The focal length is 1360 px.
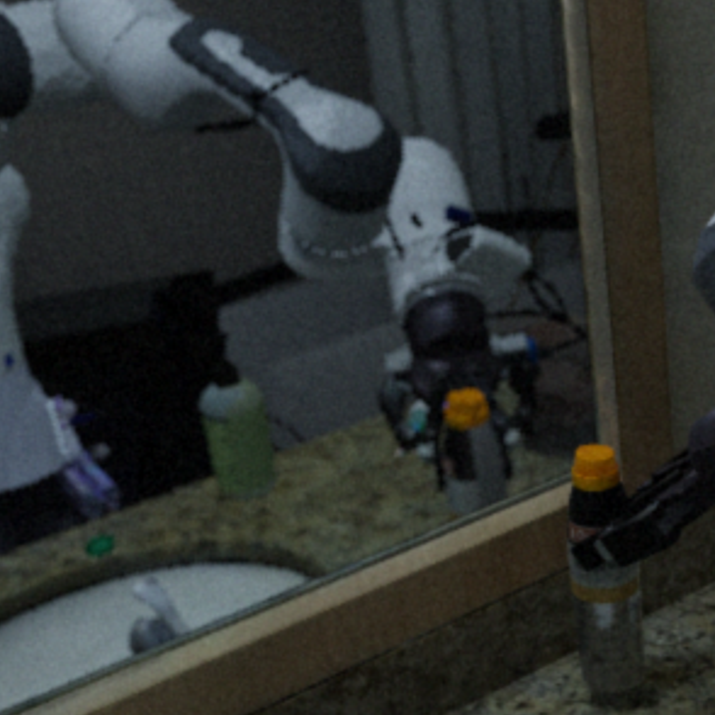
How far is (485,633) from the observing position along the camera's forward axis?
3.449ft

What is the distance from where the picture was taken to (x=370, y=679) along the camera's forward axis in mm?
1003

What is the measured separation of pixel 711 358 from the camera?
3.734ft

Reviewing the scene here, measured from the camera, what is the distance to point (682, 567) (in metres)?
1.150

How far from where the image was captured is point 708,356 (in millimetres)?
1136

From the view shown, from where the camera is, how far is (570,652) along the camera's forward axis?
1103mm

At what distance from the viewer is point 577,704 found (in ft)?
3.400
